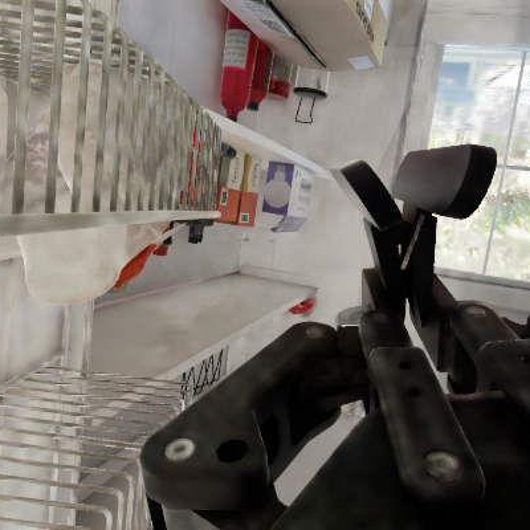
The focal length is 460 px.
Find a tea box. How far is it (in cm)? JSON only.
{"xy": [256, 162], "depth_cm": 108.9}
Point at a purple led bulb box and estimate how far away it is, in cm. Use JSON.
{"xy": [289, 203], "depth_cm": 115.8}
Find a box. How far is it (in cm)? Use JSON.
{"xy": [243, 216], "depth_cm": 108.0}
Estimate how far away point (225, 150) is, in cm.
89.7
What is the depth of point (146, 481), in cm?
8.2
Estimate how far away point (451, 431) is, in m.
0.078
